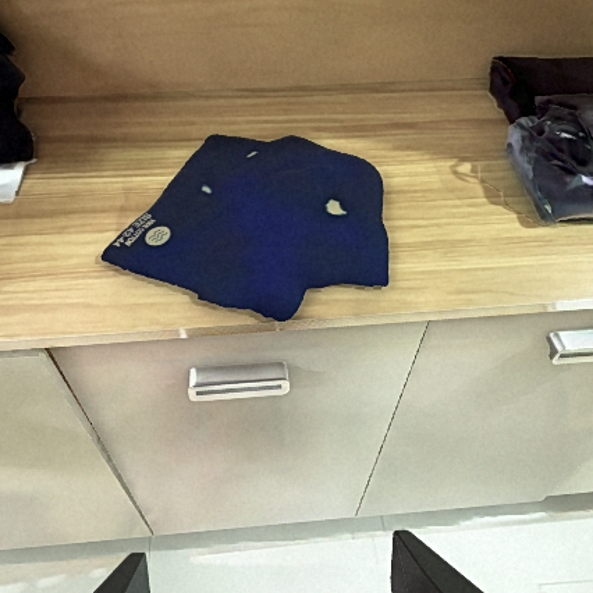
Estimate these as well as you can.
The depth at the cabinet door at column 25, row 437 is 0.627m.
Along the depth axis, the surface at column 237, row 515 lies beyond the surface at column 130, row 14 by 0.267m.
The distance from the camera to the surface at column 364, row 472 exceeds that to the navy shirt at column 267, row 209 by 0.270m.
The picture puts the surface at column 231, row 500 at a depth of 0.901m.
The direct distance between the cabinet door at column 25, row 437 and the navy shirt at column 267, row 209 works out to 0.404m.
